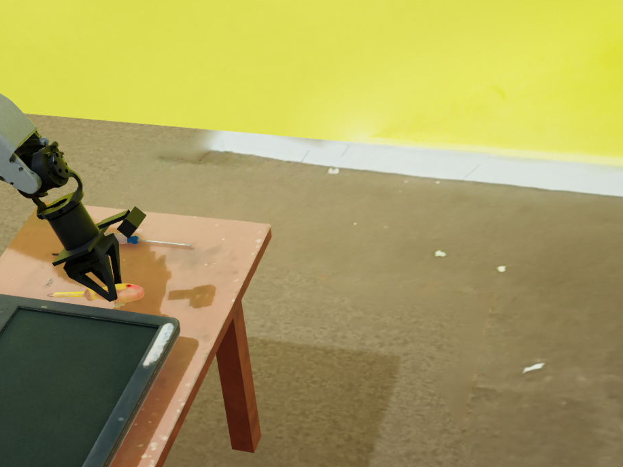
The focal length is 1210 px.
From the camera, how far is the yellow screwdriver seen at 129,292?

1.81 m

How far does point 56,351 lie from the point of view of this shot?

1.76 m

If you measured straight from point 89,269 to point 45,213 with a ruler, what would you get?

0.10 m

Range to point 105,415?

1.65 m

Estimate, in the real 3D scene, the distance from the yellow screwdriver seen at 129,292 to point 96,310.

0.06 m

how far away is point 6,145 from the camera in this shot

1.69 m

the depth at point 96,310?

1.82 m

